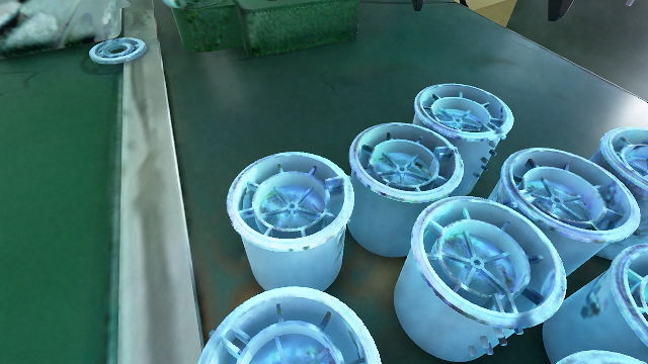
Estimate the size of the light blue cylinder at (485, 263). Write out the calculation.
True size ≈ 7.2 cm
Opposite edges: (398, 319), (540, 229)
Size in the image = √((540 - 398)² + (319 - 229)²) = 168 px
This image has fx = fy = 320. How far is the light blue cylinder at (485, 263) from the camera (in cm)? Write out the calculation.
Distance from the camera = focal length · true size / size in the image = 320 · 7.2 / 168 = 13.7 cm
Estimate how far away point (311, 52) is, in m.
0.348
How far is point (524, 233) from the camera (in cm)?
13.0
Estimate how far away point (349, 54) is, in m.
0.346
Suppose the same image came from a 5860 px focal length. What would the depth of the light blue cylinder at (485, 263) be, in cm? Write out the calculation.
Distance from the camera = focal length · true size / size in the image = 5860 · 7.2 / 168 = 251.1 cm
